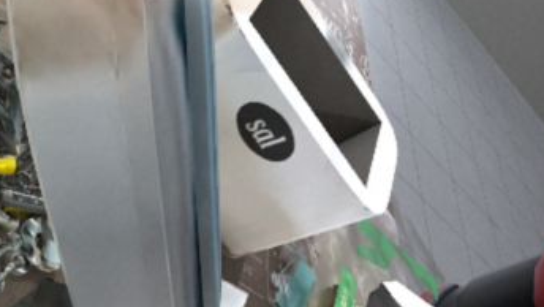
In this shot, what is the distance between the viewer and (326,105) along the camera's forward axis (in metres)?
0.51

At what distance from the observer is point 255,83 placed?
41.1cm

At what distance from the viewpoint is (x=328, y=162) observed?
0.42m

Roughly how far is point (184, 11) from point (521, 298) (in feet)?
6.36

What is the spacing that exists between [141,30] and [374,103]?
1.372 feet

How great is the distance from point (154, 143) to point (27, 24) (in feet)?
0.08

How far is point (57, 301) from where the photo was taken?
0.420 feet

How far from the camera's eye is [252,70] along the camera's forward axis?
408 millimetres

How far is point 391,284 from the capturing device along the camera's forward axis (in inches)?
5.55

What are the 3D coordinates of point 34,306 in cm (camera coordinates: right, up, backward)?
(-3.6, -2.3, -12.4)

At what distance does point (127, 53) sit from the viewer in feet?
0.33

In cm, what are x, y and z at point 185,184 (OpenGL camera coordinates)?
(-1.3, -0.5, -12.4)

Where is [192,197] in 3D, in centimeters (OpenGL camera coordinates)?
(-1.2, -0.7, -12.7)

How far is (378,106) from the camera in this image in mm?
519

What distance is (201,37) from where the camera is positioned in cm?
12.6

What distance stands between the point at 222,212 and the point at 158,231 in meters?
0.34

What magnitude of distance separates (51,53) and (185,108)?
2.2 cm

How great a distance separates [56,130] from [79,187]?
10 millimetres
